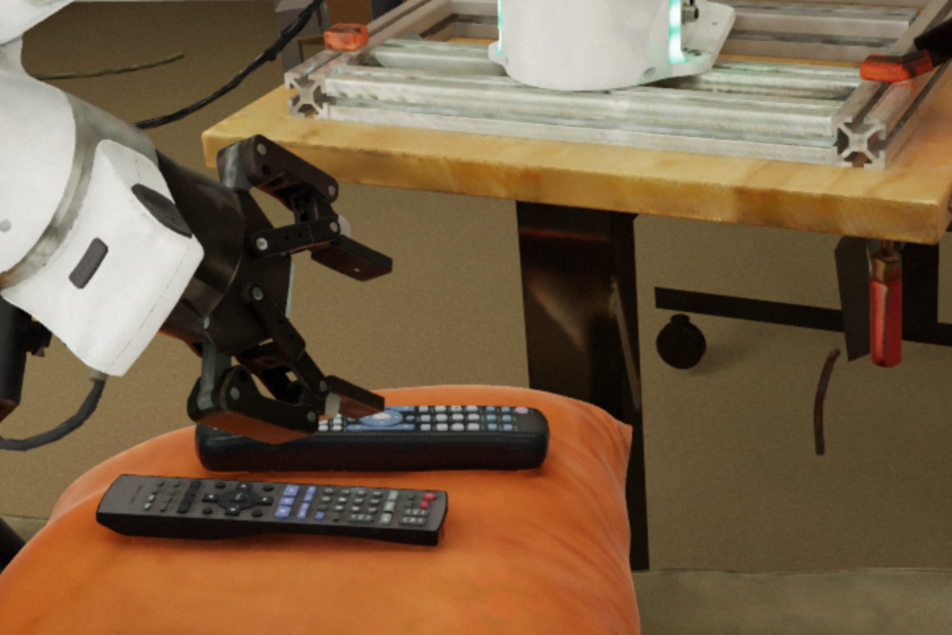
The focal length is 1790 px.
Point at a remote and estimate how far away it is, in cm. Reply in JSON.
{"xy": [279, 507], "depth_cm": 98.2}
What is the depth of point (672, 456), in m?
2.423
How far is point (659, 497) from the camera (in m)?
2.329
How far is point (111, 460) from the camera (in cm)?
114.0
